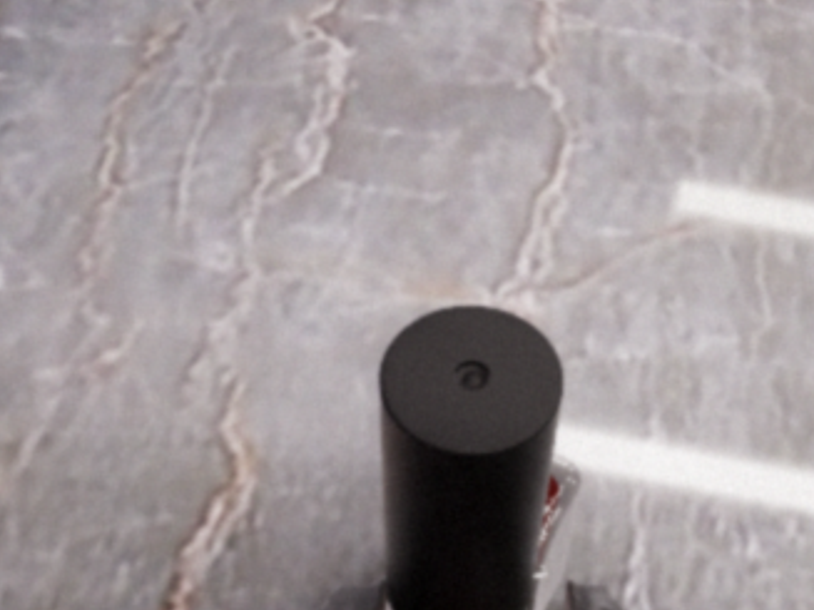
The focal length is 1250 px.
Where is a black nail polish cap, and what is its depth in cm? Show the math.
Pixel: (464, 364)
Endpoints: (383, 478), (549, 478)
Apparent span = 549 − 383 = 166 px
Real span ≈ 1.4 cm
Distance from the camera = focal length × real span / apparent span = 1250 × 1.4 / 166 = 10.5 cm
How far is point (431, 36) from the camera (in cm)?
22.4
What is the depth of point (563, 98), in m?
0.217
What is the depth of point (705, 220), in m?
0.202
